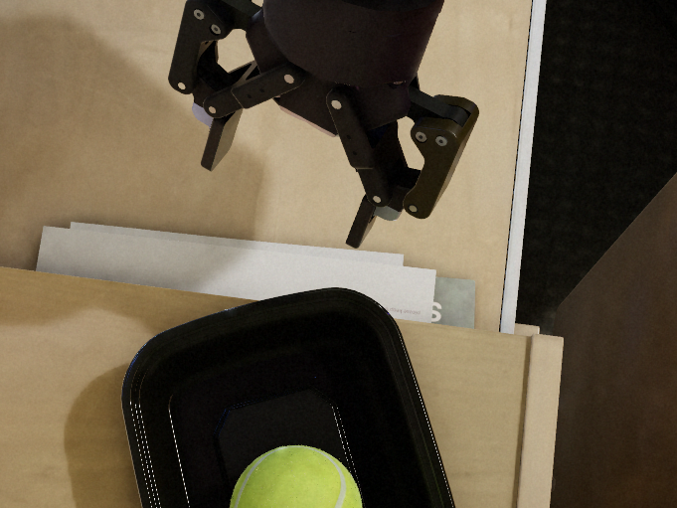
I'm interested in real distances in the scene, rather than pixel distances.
The vector from the spot at pixel column 306, row 86 to the spot at pixel column 530, row 448 has a length of 24.3 cm.
The spot at pixel column 658, row 462 lies at roughly 88.7 cm from the camera.
Comparing how far the spot at pixel column 306, row 86 and the spot at pixel column 548, row 386 are from the camera, the farther is the spot at pixel column 548, row 386.
The vector from the spot at pixel column 658, row 462 to the spot at pixel column 460, row 342 has a length of 22.1 cm.
The spot at pixel column 224, row 77 lies at roughly 65.6 cm from the camera.
The distance between the lens and the spot at pixel column 530, row 448 is 72.6 cm.
